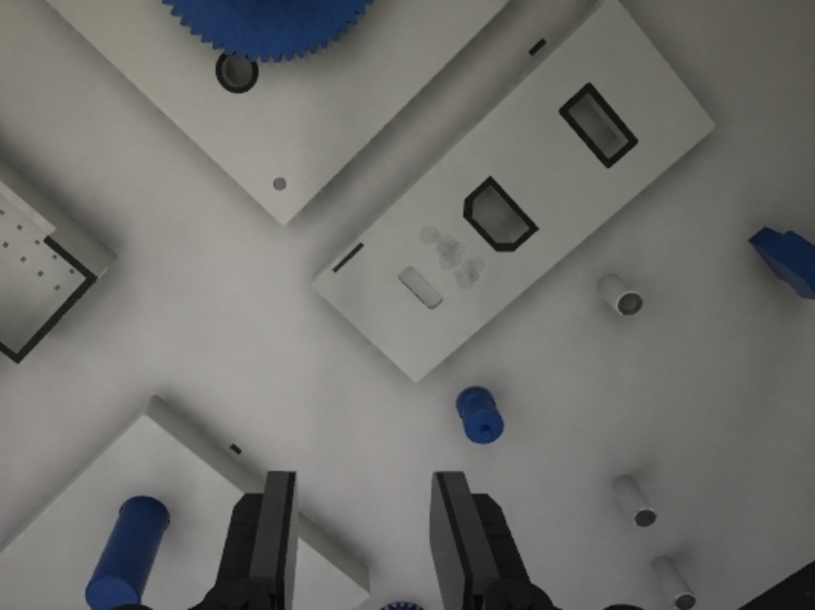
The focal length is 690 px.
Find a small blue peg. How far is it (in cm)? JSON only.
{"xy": [482, 410], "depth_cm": 21.4}
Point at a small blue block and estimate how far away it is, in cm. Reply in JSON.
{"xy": [774, 245], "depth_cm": 19.8}
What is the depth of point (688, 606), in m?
0.238
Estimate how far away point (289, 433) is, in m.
0.236
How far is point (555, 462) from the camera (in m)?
0.239
